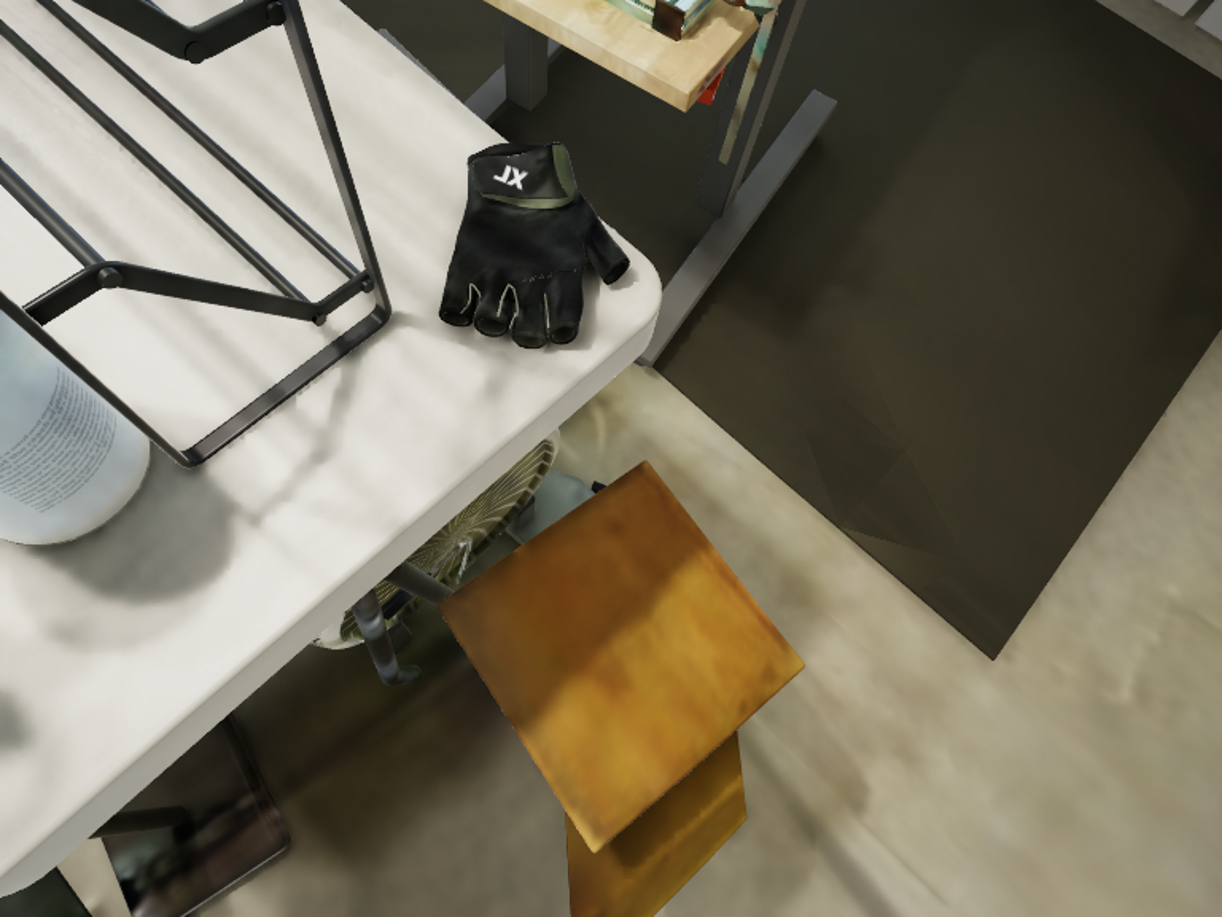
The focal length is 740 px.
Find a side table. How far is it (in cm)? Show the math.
Location: (607, 597)
Edge pixels: (519, 547), (725, 843)
Span in pixels = √((725 - 519)² + (843 - 547)²) = 361 px
Physical span ≈ 40.2 cm
Depth = focal length × physical span / span in pixels = 740 × 40.2 / 361 = 82.4 cm
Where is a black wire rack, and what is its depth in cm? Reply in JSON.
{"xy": [150, 24], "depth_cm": 29.5}
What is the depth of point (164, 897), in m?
1.074
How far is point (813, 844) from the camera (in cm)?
122.6
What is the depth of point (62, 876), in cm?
110.1
